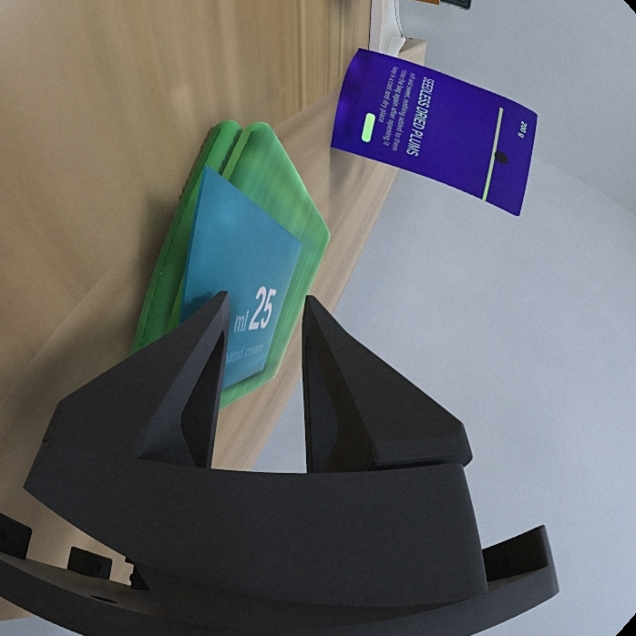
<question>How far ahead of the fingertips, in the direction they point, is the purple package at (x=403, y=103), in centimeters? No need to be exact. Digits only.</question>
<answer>22</answer>
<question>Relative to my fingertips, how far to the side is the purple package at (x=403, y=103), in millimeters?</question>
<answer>right by 118</answer>
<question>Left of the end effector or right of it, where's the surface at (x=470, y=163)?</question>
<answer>right</answer>
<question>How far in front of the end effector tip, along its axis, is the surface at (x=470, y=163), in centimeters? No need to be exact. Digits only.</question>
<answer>19</answer>
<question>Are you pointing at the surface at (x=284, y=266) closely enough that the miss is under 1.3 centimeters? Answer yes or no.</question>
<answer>no</answer>
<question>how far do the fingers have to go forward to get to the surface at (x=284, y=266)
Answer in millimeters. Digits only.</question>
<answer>61</answer>
